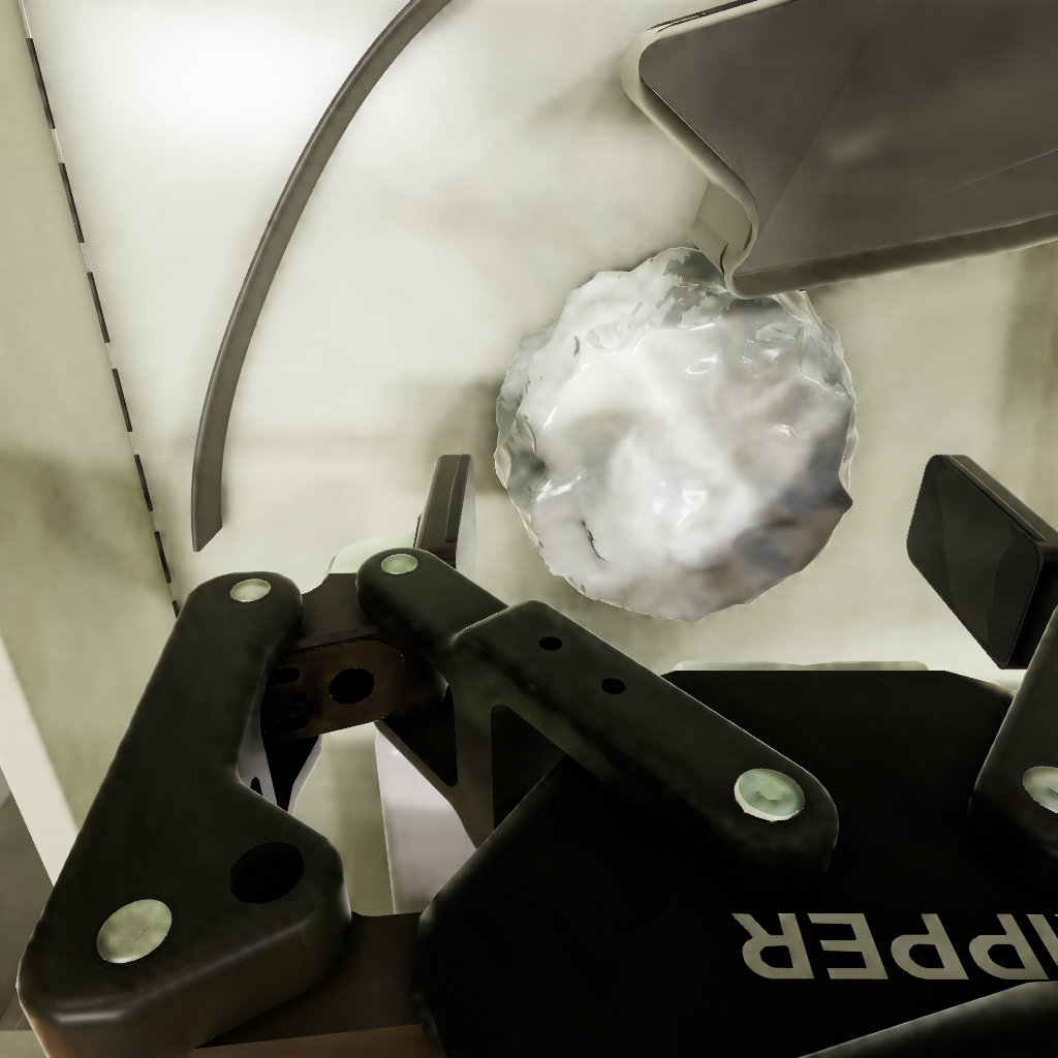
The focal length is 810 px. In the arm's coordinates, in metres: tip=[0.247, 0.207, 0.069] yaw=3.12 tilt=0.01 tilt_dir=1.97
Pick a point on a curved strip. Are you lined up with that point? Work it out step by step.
Curved strip: at (407, 24)
Spot straight below the gripper: (665, 431)
Offset right in the image ≈ -0.052 m
Offset up in the image ≈ 0.077 m
Image right, in the arm's axes = (cos(yaw), sin(yaw)) = (cos(3.12), sin(3.12)) = (-1.000, 0.022)
Image up, in the arm's axes = (-sin(yaw), cos(yaw)) = (-0.022, -1.000)
Move = offset right × image right + offset up × image up = -0.052 × (-1.000, 0.022) + 0.077 × (-0.022, -1.000) = (0.050, -0.078) m
New position = tip + move = (0.247, 0.207) + (0.050, -0.078) = (0.297, 0.129) m
Distance to move = √(0.050² + (-0.078)²) = 0.093 m
Lined up (within 0.02 m)? 0.093 ≥ 0.02, so no
